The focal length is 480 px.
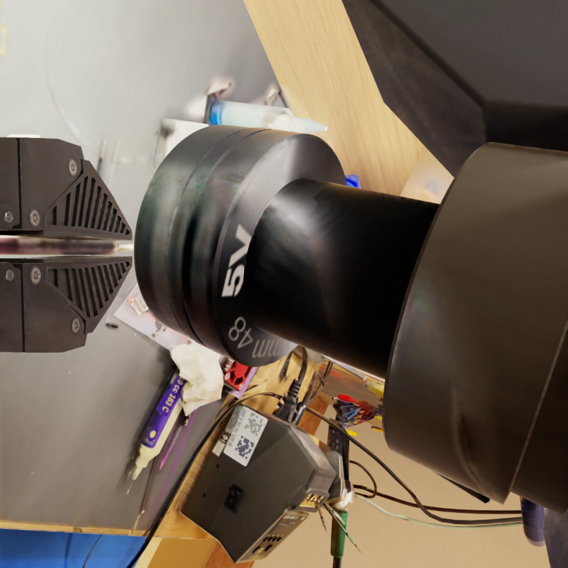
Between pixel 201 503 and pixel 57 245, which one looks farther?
pixel 201 503

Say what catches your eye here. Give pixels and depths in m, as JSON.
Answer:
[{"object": "dark grey soldering station", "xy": [257, 465], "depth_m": 0.468}, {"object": "white crumpled tissue", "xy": [201, 361], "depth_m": 0.391}]

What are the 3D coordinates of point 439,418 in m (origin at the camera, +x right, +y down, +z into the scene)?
(0.030, 0.026, 0.093)

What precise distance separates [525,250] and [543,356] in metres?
0.02

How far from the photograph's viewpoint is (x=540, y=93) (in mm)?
97

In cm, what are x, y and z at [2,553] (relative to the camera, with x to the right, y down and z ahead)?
(-24.1, 23.1, 41.2)

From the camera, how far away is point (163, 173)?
135 millimetres

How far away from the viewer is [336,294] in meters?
0.12

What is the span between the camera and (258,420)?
490mm

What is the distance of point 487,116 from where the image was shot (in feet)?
0.34

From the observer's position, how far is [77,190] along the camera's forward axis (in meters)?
0.16

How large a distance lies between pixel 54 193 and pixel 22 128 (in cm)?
14.1

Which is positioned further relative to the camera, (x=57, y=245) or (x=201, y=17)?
(x=201, y=17)

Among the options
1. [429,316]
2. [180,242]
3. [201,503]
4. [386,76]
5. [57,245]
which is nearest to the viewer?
[429,316]

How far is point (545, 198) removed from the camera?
0.289 feet

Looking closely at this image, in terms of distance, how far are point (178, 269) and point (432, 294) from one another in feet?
0.23

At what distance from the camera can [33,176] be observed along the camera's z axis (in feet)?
0.43

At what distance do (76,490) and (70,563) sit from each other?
0.19 metres
